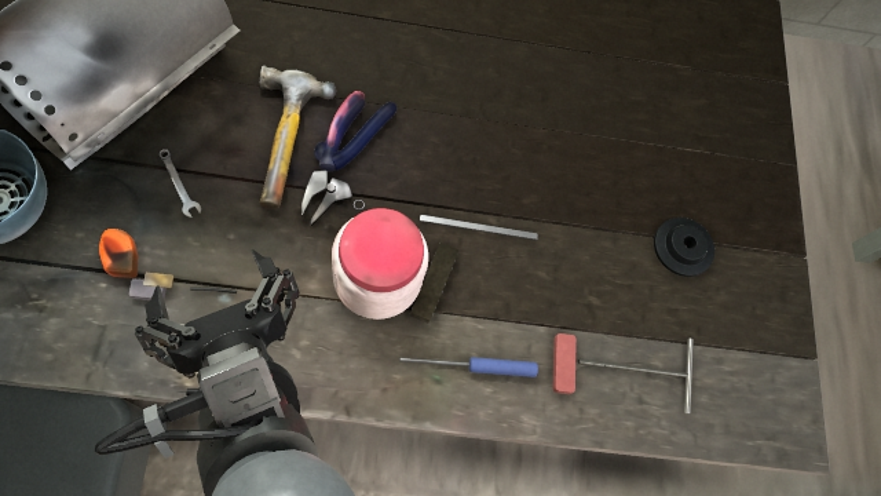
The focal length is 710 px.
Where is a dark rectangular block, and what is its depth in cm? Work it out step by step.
Location: (421, 303)
Edge pixels: (419, 319), (449, 246)
Apparent span = √((449 - 419)² + (319 - 246)²) = 79 px
True span ≈ 10.6 cm
Depth = focal length · true span / apparent span = 710 · 10.6 / 79 = 95.3 cm
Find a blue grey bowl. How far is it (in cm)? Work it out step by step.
Location: (14, 228)
Edge pixels: (23, 142), (23, 234)
Apparent span = 234 - 142 = 92 px
True span ≈ 11.3 cm
Depth = focal length · true span / apparent span = 710 · 11.3 / 92 = 87.2 cm
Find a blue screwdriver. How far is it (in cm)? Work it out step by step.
Location: (503, 367)
Edge pixels: (400, 359), (537, 369)
Apparent span = √((537 - 400)² + (369 - 359)²) = 137 px
True span ≈ 17.4 cm
Depth = focal length · true span / apparent span = 710 · 17.4 / 137 = 90.2 cm
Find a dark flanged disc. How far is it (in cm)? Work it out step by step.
Location: (699, 247)
Edge pixels: (654, 247), (714, 247)
Apparent span = 714 - 654 = 60 px
True span ≈ 8.8 cm
Depth = focal length · true span / apparent span = 710 · 8.8 / 60 = 104.1 cm
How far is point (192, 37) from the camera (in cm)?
90.0
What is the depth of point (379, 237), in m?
0.825
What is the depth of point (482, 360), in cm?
89.5
